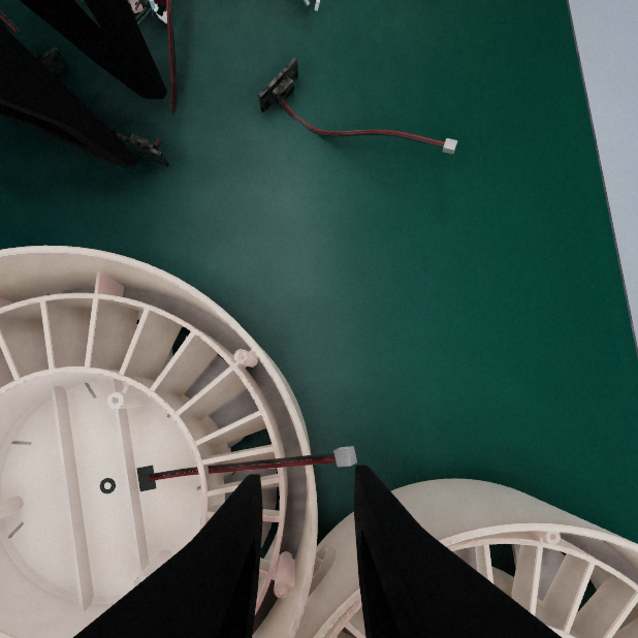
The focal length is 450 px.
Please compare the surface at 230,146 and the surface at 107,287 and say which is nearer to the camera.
the surface at 107,287
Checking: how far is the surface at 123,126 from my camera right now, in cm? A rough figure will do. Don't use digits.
nineteen centimetres
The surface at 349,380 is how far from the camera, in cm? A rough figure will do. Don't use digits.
eighteen centimetres
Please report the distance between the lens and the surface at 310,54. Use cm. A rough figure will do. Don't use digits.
twenty centimetres
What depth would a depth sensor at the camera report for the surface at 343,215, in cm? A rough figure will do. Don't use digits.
nineteen centimetres
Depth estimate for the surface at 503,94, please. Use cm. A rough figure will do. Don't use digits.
twenty centimetres
